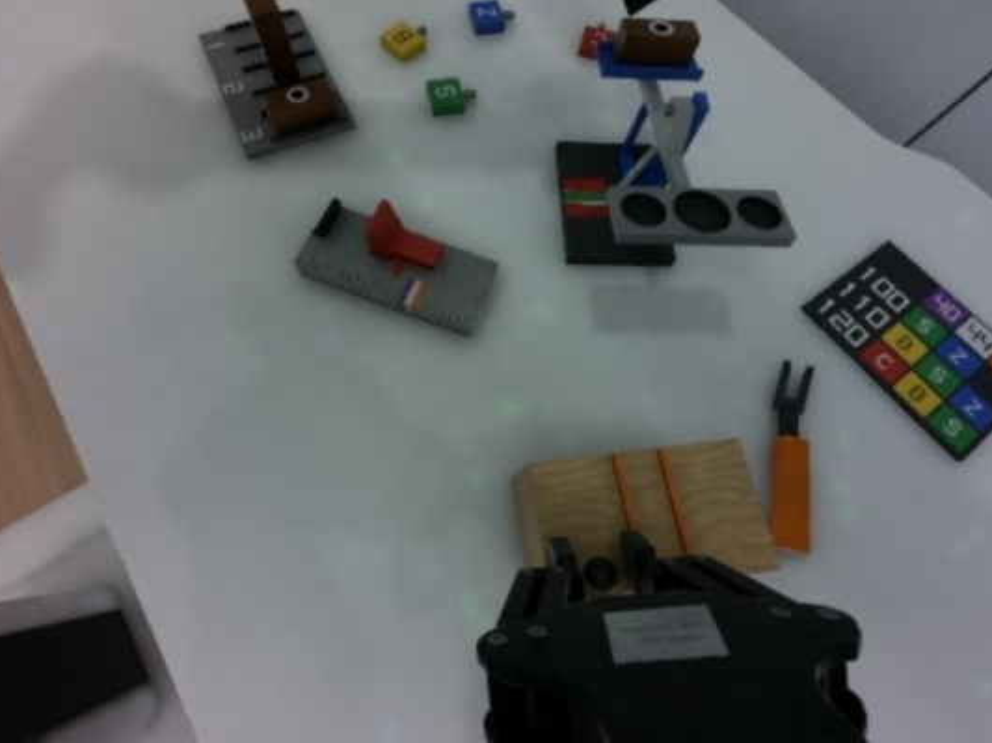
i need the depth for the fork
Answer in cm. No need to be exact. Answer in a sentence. Its depth is about 24 cm.
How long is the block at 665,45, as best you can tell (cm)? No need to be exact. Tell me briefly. Roughly 5 cm at its longest.
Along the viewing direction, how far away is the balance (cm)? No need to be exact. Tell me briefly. Close to 31 cm.
